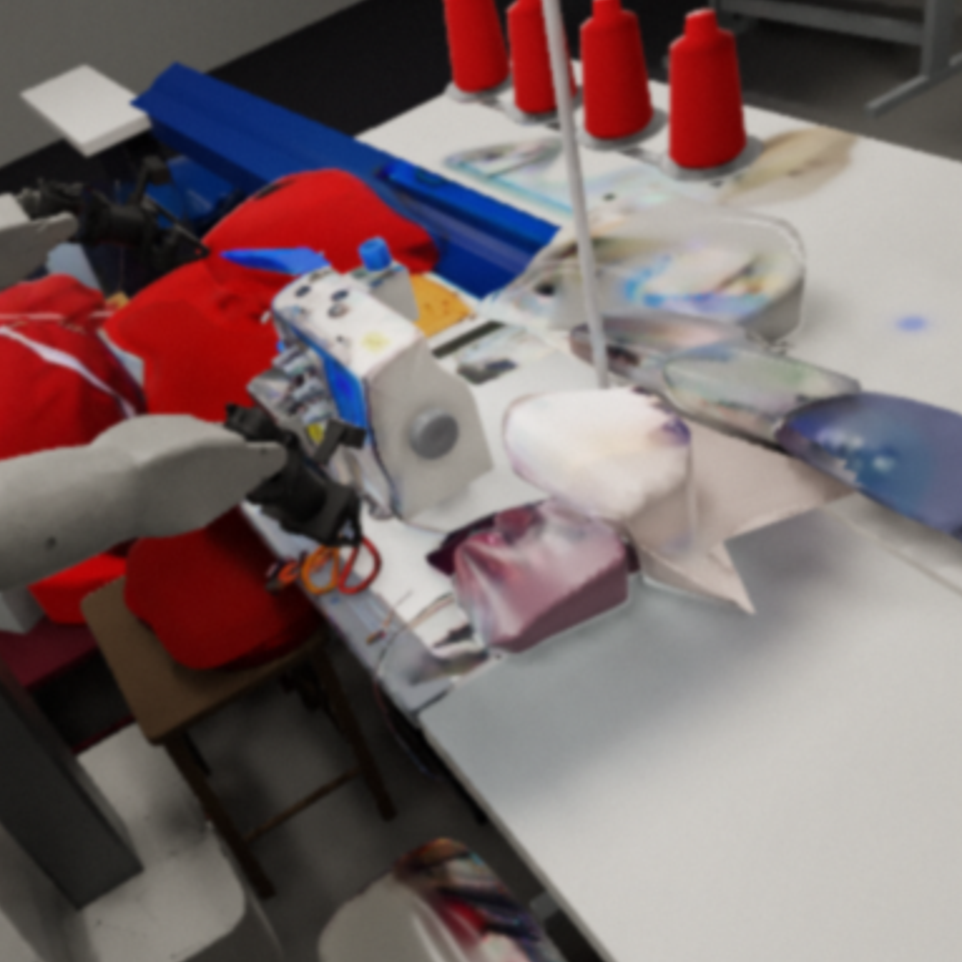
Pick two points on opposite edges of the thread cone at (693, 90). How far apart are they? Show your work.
True size ≈ 6.1 cm
Edges: (668, 90), (740, 90)
Size in the image = 740 − 668 = 72 px
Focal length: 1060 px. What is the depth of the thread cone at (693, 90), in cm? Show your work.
Distance from the camera = focal length × true size / size in the image = 1060 × 6.1 / 72 = 89.8 cm
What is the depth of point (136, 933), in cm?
163.1
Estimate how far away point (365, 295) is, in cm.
136.2
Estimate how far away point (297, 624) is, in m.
1.597
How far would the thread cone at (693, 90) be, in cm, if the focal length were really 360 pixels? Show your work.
Distance from the camera = focal length × true size / size in the image = 360 × 6.1 / 72 = 30.5 cm
